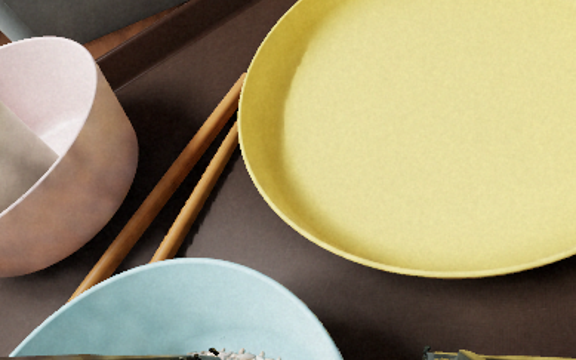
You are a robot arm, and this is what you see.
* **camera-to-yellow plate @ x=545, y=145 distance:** 16.6 cm
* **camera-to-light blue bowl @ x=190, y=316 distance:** 16.1 cm
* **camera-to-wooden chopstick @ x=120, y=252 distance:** 20.9 cm
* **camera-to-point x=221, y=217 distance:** 20.7 cm
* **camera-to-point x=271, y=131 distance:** 21.6 cm
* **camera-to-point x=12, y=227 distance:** 18.6 cm
